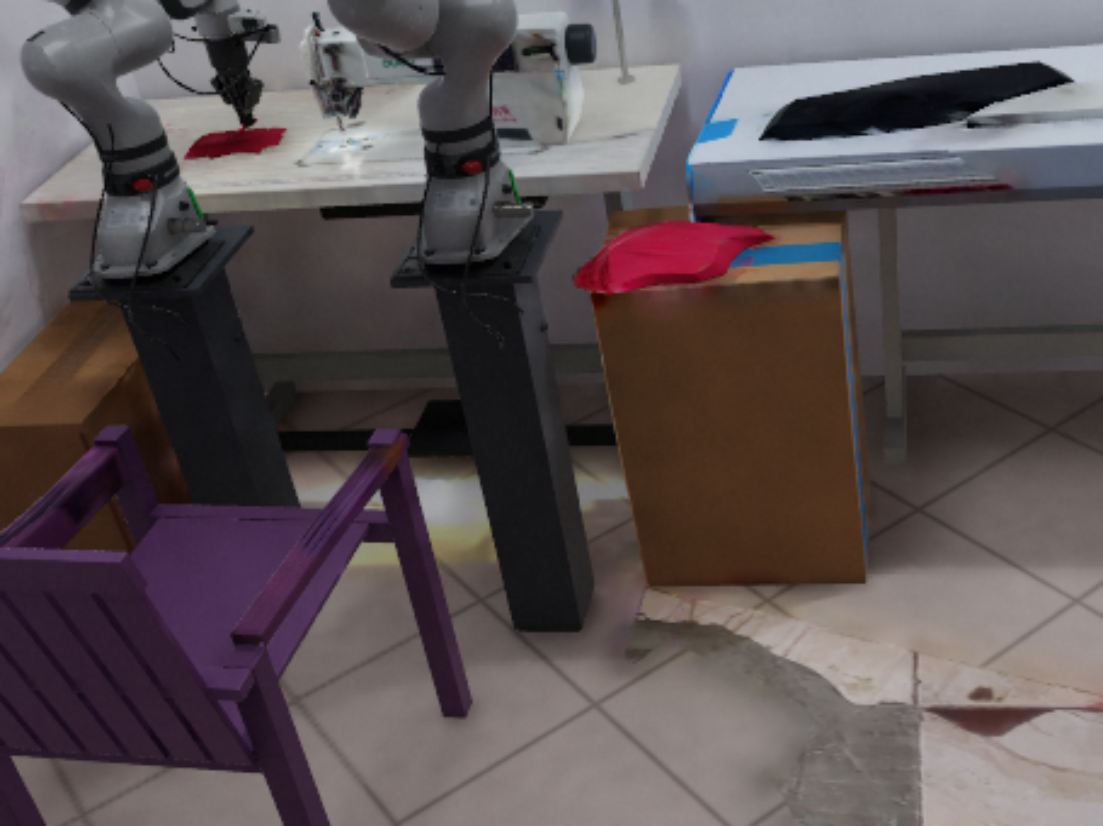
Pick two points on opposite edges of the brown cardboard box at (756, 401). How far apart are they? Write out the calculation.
Real size: about 46.9 cm
Edges: (611, 414), (862, 392)
Size in pixels = sqrt((862 - 611)^2 + (414 - 392)^2) = 252 px
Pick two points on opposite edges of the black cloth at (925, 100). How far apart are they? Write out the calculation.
Real size: about 56.6 cm
Edges: (766, 127), (1068, 77)
Size in pixels = sqrt((1068 - 766)^2 + (127 - 77)^2) = 306 px
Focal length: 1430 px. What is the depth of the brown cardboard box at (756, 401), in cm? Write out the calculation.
Distance = focal length * real size / size in pixels = 1430 * 46.9 / 252 = 266.1 cm
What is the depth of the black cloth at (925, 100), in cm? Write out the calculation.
Distance = focal length * real size / size in pixels = 1430 * 56.6 / 306 = 264.5 cm
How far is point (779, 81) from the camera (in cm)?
285.6
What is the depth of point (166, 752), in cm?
193.1
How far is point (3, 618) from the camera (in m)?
1.737
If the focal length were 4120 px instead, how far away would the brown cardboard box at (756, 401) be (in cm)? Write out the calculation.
Distance = focal length * real size / size in pixels = 4120 * 46.9 / 252 = 766.8 cm
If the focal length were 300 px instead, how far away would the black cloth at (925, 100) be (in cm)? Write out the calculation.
Distance = focal length * real size / size in pixels = 300 * 56.6 / 306 = 55.5 cm
